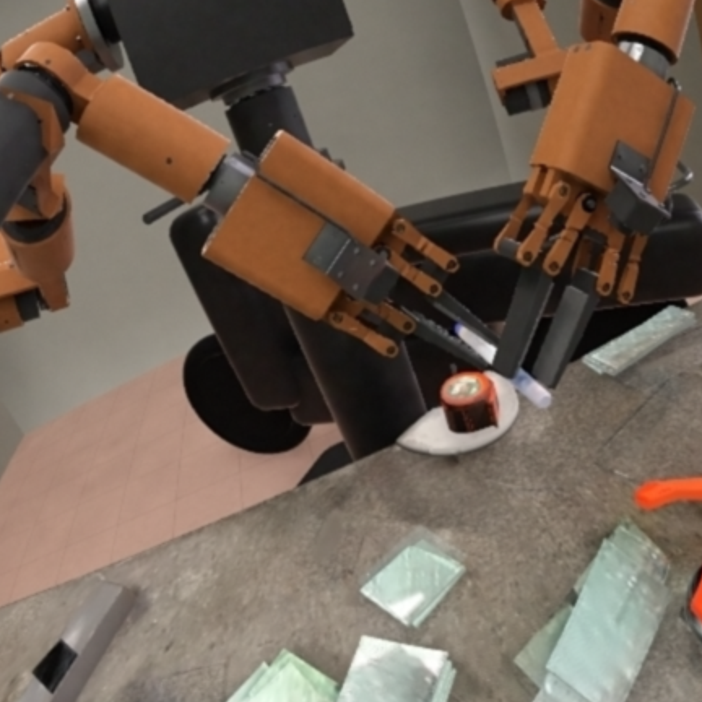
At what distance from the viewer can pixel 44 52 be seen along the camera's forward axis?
22.5 centimetres

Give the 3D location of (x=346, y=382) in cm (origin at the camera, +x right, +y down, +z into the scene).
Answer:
(-0.6, 4.8, 81.2)

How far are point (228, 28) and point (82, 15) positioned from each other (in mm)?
193

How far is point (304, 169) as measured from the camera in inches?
11.21

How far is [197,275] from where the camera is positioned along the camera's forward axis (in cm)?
145.6

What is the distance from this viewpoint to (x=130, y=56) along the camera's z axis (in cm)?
55.8

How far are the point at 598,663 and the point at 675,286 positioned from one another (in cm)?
109.3

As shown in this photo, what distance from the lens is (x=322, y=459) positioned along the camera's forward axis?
3.914 ft

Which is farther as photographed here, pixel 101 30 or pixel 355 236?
pixel 101 30

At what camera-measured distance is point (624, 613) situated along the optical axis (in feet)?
0.97

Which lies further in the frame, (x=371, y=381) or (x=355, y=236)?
(x=371, y=381)

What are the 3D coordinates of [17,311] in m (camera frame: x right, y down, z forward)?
(-0.336, -0.044, 0.465)

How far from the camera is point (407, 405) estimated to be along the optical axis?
85.3 centimetres

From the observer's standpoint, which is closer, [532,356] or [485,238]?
[485,238]

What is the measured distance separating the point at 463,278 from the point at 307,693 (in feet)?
3.57

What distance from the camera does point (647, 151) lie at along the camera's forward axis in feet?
0.86

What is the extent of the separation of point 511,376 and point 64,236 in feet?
1.09
